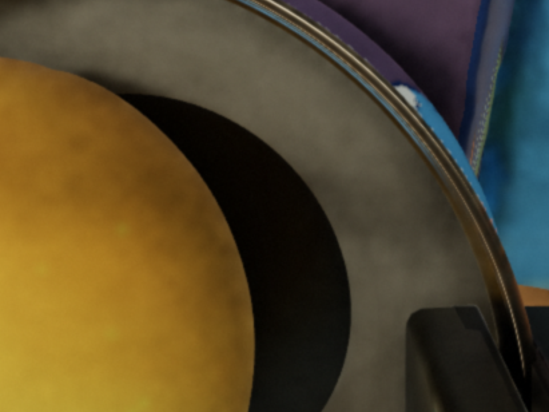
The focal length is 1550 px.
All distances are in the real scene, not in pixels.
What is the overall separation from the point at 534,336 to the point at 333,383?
0.130 feet

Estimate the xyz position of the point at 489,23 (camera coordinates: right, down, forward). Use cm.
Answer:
(2.7, -2.3, 19.3)

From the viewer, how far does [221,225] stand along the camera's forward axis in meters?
0.159

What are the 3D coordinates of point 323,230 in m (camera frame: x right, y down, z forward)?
(0.006, 0.003, 0.184)

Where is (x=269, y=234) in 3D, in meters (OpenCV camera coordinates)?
(-0.001, 0.003, 0.185)

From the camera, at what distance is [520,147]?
0.259 meters

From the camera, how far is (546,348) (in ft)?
0.502

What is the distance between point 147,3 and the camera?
0.589 ft

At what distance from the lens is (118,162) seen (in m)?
0.149

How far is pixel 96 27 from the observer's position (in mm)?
182

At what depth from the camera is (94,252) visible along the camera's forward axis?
142 millimetres

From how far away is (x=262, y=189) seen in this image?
18.4 cm

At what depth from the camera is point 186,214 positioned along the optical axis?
0.501ft
